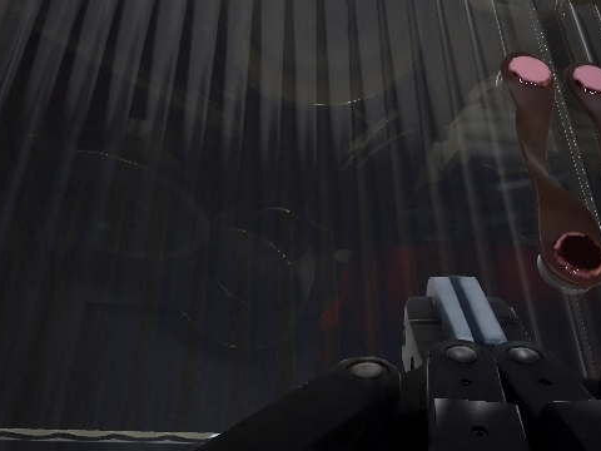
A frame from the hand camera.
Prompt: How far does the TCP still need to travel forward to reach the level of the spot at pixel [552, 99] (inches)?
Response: about 3 inches

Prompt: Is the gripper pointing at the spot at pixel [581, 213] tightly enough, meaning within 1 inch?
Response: no

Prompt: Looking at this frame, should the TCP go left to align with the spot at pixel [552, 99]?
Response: no

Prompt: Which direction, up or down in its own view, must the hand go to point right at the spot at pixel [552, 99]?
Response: up

